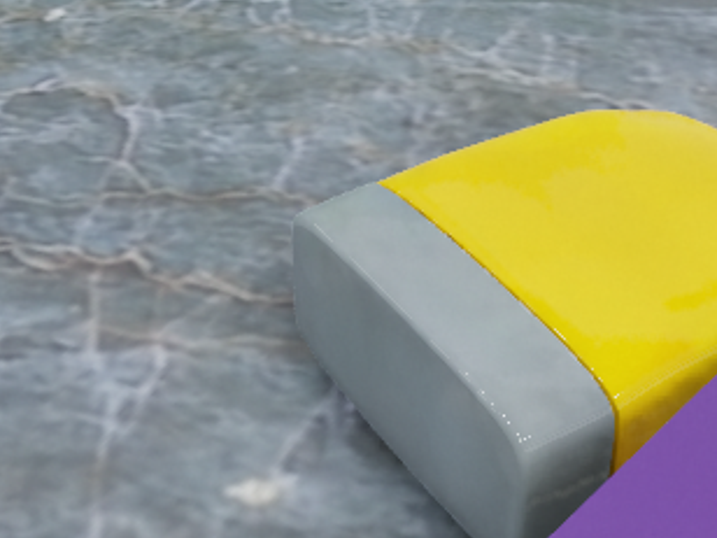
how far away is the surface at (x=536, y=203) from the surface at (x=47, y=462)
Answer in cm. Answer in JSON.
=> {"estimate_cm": 6.1}
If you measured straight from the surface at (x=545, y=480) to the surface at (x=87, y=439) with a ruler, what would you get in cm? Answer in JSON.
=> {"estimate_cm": 5.6}
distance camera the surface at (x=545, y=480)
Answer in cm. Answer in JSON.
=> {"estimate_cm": 13.8}
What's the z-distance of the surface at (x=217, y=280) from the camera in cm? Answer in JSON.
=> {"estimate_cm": 18.6}
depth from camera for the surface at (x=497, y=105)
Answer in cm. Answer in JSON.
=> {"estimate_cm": 21.3}
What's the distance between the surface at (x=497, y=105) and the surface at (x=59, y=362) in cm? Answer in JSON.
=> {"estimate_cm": 7.6}
